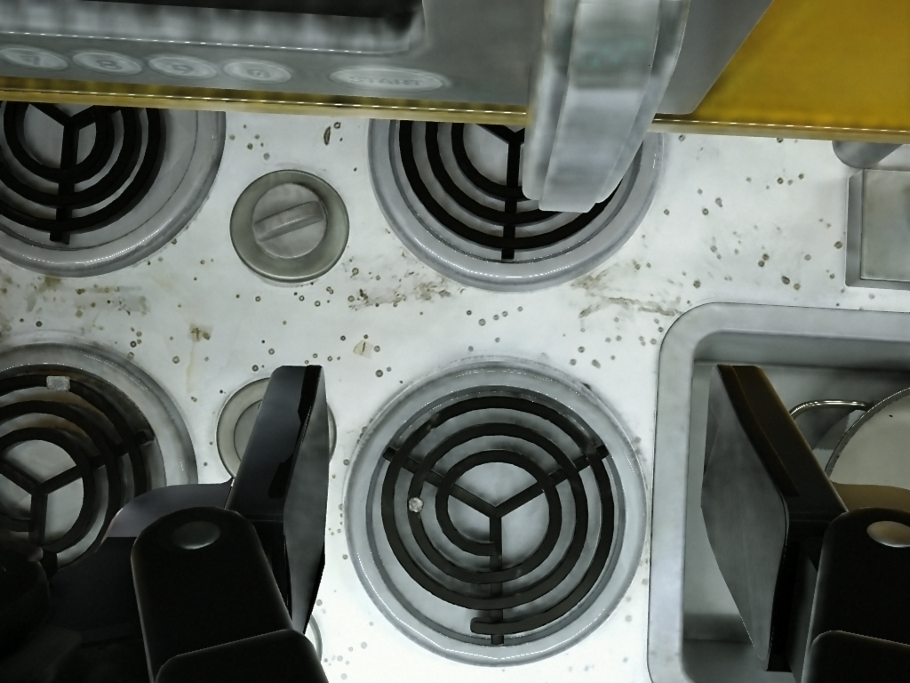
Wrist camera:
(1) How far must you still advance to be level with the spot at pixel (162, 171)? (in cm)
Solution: 35.7
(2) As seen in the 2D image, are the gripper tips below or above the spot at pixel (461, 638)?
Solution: above
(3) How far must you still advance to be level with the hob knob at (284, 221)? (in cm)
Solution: 32.7
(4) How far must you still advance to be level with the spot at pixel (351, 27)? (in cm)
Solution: 9.4
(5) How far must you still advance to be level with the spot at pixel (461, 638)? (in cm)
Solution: 25.3
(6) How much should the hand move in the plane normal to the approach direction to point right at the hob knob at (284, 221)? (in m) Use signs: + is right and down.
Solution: -0.083, 0.070
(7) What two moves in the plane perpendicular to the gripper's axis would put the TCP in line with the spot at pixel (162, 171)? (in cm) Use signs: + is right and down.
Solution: -14.3, 5.4
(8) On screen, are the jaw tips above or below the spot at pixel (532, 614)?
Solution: above
